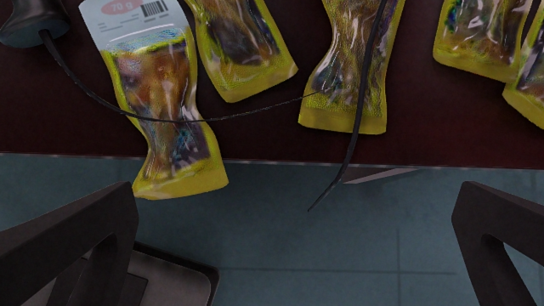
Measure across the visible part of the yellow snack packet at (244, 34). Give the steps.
True size ≈ 6.8 cm
Edge pixels: (200, 57), (273, 20)
Size in the image = √((273 - 200)² + (57 - 20)²) = 82 px
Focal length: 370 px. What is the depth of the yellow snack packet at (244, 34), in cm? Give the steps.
Distance = focal length · true size / size in the image = 370 · 6.8 / 82 = 30.7 cm
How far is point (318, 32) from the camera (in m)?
0.32
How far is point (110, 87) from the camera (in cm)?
31.4
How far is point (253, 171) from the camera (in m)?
1.08
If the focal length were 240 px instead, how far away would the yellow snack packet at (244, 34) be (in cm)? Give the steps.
Distance = focal length · true size / size in the image = 240 · 6.8 / 82 = 19.9 cm
